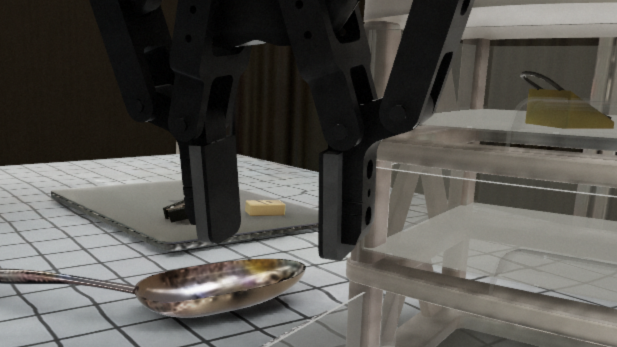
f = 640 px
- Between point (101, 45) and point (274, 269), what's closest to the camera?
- Point (274, 269).
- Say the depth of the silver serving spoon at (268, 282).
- Approx. 17.9 in.
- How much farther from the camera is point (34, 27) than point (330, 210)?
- Approx. 45.6 in.
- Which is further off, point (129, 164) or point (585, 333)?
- Point (129, 164).
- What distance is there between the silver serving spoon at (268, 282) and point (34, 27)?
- Approx. 44.8 in.
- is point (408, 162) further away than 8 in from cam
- Yes.
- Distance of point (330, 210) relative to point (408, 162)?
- Approx. 3.3 in.
